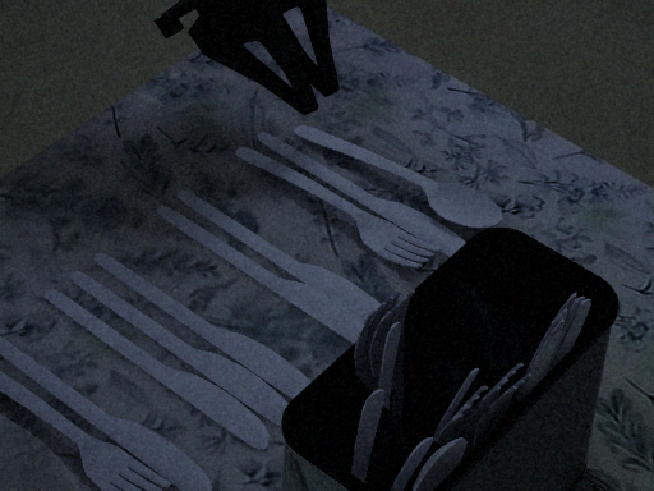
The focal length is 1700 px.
Distance of the white plastic spoon located at (455, 201) from the lens? Answer in a sentence. -> The image puts the white plastic spoon located at (455, 201) at a depth of 1.06 m.
I want to know how far point (510, 22) is from the camera. Tell me briefly. -> The image puts point (510, 22) at a depth of 2.42 m.
In terms of distance to the camera, which is greater: point (120, 70) or the white plastic fork located at (107, 459)? Answer in a sentence. -> Comparing how far point (120, 70) and the white plastic fork located at (107, 459) are from the camera, the farther is point (120, 70).
Now find how far point (98, 292) is from the white plastic spoon located at (455, 201). Answer in a sentence. -> The Euclidean distance from the white plastic spoon located at (455, 201) to point (98, 292) measures 0.23 m.
Of the two, the white plastic knife located at (167, 453) and point (51, 114), which is closest to the camera? Answer in a sentence. -> Of the white plastic knife located at (167, 453) and point (51, 114), the shallower in depth is the white plastic knife located at (167, 453).
the depth at point (415, 223)? Answer in a sentence. -> From the viewpoint of this photo, point (415, 223) is 1.04 m away.
